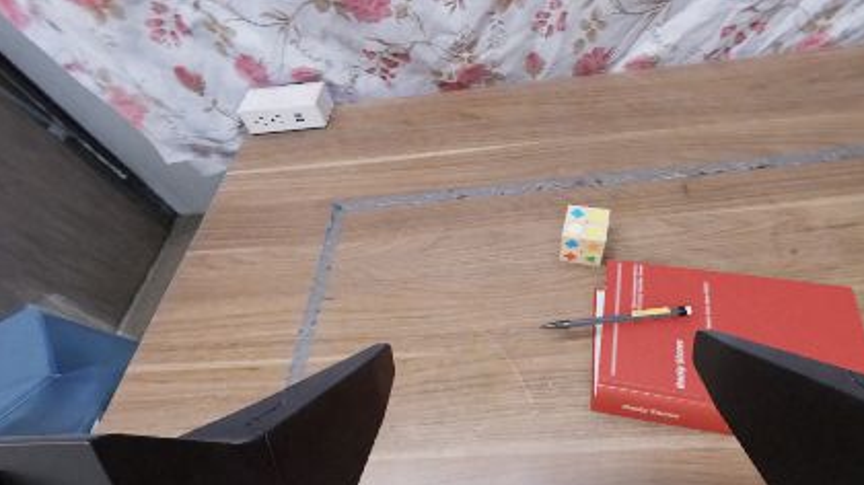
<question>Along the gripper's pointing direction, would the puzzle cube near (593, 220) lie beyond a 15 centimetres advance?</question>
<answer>Yes</answer>
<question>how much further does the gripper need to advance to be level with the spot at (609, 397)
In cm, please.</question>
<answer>Approx. 20.7 centimetres.</answer>
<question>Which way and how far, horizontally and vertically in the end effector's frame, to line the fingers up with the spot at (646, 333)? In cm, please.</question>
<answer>Aligning the claw with the spot at (646, 333) in gripper coordinates takes 13.3 centimetres to the right and 11.2 centimetres down.</answer>
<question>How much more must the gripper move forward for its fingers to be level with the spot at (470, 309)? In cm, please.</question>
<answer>About 32.2 centimetres along the axis.</answer>
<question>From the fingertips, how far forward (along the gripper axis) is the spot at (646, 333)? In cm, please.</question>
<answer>Still 24.7 centimetres.</answer>
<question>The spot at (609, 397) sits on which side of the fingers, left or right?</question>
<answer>Right!</answer>
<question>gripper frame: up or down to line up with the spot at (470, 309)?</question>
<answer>For pointing at the spot at (470, 309), the required vertical shift in the gripper's frame is down.</answer>
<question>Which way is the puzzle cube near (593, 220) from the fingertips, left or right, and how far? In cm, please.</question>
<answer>9.4 centimetres to the right to line up with the puzzle cube near (593, 220).</answer>
